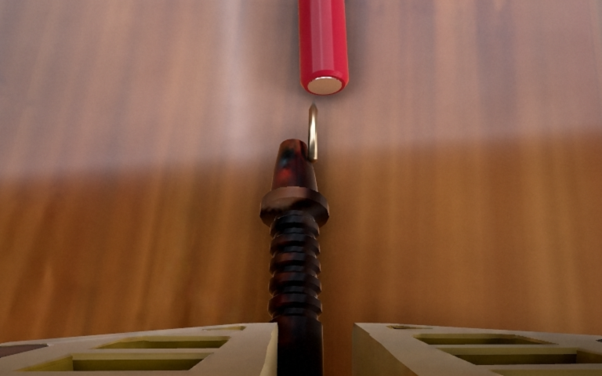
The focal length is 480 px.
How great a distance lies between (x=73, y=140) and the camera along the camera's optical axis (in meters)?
0.104

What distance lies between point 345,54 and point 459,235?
0.147ft

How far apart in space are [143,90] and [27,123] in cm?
2.6

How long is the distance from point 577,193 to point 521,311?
0.093 feet

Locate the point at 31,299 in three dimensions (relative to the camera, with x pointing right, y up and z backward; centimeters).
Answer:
(-5.4, -2.2, -9.5)

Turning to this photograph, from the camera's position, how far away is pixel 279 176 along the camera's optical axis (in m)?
0.087

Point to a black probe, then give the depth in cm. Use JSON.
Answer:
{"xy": [295, 203], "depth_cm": 8.2}

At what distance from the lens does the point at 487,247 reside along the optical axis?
0.319 ft

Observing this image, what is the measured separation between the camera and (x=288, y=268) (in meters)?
0.076

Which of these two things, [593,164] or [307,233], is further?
[593,164]

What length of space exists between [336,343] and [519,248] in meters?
0.042

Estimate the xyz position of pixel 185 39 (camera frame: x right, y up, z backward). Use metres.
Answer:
(-0.027, 0.035, -0.111)

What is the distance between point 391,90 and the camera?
107 millimetres

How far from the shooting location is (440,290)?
95 mm

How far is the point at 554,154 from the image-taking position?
0.103m

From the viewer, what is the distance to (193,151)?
0.103m

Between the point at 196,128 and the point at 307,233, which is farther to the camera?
the point at 196,128
